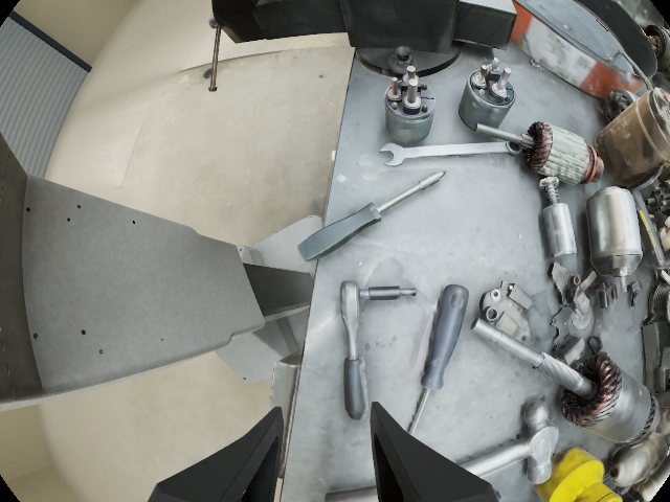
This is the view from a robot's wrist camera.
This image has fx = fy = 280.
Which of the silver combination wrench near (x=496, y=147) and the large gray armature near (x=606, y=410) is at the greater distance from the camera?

silver combination wrench

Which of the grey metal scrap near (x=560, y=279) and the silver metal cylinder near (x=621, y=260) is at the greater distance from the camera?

grey metal scrap

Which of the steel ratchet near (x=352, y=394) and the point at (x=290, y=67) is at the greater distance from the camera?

point at (x=290, y=67)

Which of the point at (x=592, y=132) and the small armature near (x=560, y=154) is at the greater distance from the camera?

point at (x=592, y=132)

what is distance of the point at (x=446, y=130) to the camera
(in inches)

10.1

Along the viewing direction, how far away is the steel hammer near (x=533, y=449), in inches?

6.9

